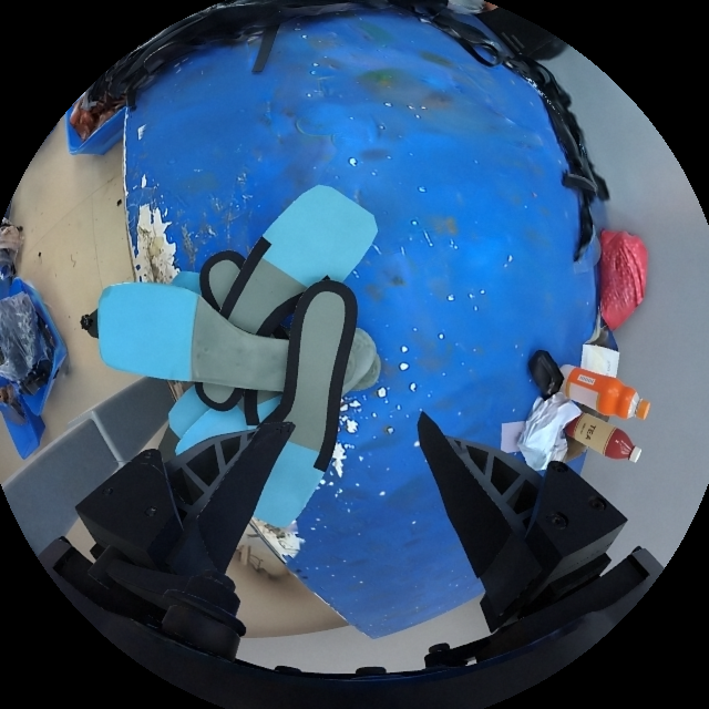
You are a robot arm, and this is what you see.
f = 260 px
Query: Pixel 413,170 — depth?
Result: Pixel 413,170 is at a depth of 10.8 inches.
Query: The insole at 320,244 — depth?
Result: The insole at 320,244 is at a depth of 7.9 inches.
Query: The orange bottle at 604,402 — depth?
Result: The orange bottle at 604,402 is at a depth of 11.3 inches.
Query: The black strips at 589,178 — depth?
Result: The black strips at 589,178 is at a depth of 12.1 inches.
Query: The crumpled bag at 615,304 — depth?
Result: The crumpled bag at 615,304 is at a depth of 14.2 inches.
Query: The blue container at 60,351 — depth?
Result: The blue container at 60,351 is at a depth of 24.3 inches.
